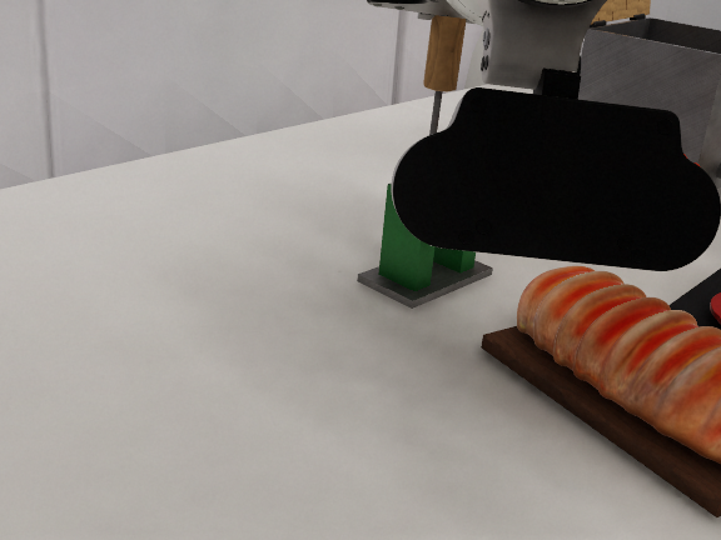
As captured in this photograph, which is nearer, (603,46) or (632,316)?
(632,316)

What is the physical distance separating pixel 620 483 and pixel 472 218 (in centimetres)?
17.2

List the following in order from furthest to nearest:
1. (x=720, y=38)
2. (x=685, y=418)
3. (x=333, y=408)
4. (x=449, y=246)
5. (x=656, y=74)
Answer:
(x=720, y=38) → (x=656, y=74) → (x=333, y=408) → (x=685, y=418) → (x=449, y=246)

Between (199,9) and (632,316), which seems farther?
(199,9)

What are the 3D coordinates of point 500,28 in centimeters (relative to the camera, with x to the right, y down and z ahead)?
(4.0, -7.0, 25.5)

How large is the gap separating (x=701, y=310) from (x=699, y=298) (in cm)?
1.8

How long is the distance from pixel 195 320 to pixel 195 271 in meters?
0.06

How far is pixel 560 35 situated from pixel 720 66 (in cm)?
45.2

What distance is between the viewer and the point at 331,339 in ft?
1.52

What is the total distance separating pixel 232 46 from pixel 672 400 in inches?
19.42

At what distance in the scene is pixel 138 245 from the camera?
1.806ft

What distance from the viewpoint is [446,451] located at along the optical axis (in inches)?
15.07

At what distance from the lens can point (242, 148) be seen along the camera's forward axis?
0.75 meters

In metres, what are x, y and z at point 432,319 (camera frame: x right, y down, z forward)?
(0.040, 0.027, 0.493)

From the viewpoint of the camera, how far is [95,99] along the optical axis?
2.141 feet

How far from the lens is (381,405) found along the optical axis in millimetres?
411

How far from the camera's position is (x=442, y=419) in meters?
0.41

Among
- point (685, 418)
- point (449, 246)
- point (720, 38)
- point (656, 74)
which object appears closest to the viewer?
point (449, 246)

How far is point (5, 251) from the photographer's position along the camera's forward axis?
1.729 feet

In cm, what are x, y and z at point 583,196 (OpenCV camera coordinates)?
(6.5, -2.1, 25.9)

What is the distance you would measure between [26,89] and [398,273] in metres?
0.29

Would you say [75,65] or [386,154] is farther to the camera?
[386,154]

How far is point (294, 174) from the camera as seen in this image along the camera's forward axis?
696 mm
